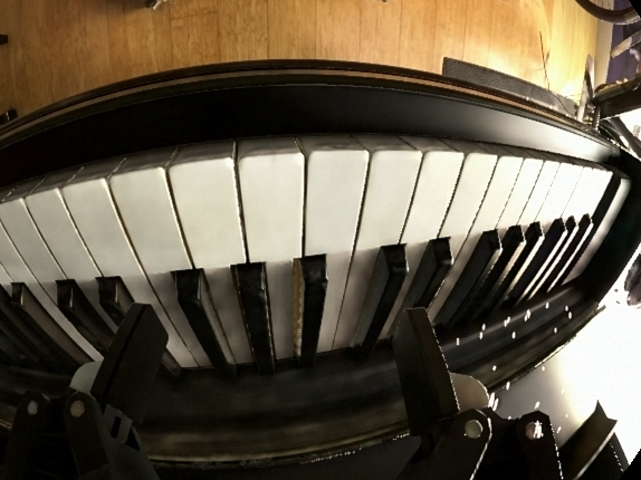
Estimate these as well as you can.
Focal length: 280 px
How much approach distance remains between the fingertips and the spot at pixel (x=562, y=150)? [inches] Looks like 3 inches.
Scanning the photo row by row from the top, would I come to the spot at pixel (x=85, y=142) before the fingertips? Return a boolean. True.
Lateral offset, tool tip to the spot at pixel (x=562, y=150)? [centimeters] Just about 21 centimeters right.
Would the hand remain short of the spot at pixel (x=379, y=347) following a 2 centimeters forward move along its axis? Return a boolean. true
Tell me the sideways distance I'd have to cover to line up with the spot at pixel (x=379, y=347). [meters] 0.07 meters right or so.
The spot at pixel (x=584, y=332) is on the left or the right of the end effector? Right, judging by the image.
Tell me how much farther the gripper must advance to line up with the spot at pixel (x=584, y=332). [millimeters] The spot at pixel (x=584, y=332) is 11 millimeters ahead.
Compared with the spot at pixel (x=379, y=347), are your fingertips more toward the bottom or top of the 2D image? The fingertips are closer to the top edge than the spot at pixel (x=379, y=347).
